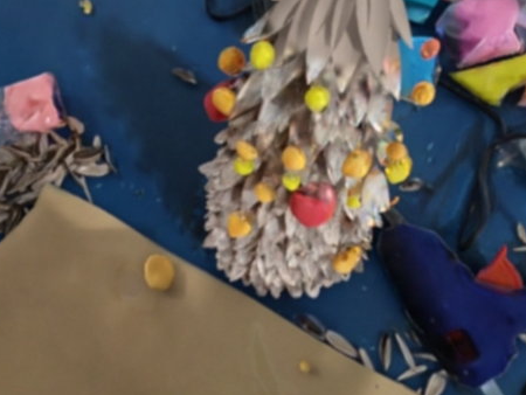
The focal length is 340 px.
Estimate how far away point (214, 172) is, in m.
0.16
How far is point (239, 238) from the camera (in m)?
0.16
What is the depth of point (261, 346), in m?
0.22
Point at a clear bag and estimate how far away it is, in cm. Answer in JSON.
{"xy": [22, 104], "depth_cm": 25.3}
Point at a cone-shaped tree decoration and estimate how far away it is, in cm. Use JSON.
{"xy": [345, 73], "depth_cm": 8.0}
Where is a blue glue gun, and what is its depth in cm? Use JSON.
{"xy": [475, 346], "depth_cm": 19.8}
